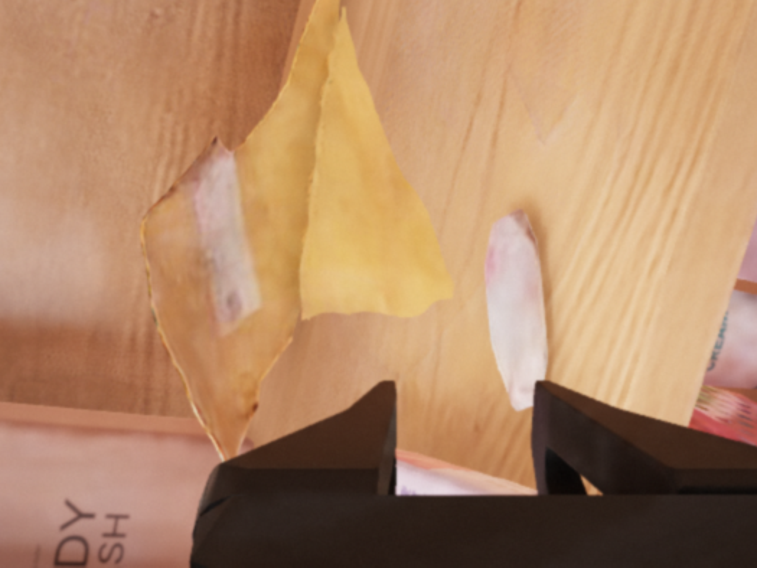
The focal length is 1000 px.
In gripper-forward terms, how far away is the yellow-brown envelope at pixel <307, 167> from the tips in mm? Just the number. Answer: 219
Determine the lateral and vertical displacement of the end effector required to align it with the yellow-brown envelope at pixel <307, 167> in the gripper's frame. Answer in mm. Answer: left 44, down 18
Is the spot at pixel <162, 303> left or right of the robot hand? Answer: left
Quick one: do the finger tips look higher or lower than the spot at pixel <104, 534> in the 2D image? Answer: Higher.
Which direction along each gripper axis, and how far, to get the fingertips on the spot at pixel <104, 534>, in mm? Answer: left 123, down 150, forward 159
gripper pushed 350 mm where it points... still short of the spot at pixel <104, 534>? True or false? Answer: False.
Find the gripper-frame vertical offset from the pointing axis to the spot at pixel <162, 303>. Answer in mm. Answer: down 43
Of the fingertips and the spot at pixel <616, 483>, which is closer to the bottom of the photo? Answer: The spot at pixel <616, 483>.
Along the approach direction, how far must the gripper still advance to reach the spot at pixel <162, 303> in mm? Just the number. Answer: 142
